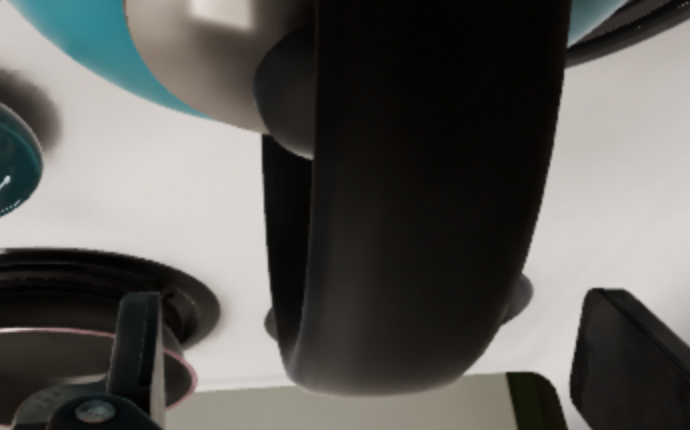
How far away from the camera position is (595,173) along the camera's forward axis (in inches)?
21.58

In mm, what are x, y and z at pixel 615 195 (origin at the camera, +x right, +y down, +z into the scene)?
(152, -11, 577)

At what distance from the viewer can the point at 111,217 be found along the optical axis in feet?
1.705

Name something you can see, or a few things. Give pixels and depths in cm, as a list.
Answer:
- black frying pan [27,329]: 53.8 cm

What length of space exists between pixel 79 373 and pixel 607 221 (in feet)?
1.284

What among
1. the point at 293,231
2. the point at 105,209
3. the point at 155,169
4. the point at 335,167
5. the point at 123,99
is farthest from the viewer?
the point at 105,209

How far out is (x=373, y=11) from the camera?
0.395 ft

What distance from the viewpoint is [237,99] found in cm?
21.9

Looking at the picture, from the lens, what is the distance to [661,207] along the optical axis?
58.8 centimetres

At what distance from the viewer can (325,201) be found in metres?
0.133

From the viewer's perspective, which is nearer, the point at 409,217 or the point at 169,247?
the point at 409,217

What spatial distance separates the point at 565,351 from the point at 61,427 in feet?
2.426

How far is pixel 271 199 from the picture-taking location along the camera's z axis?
0.254 meters

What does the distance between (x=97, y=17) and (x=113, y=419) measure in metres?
0.126

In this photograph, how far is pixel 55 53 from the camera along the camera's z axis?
0.385m

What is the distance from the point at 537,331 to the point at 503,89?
676 millimetres

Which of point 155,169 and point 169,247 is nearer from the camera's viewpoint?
point 155,169

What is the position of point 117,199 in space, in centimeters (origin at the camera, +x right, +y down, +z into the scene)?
(-12.3, -0.9, 50.2)
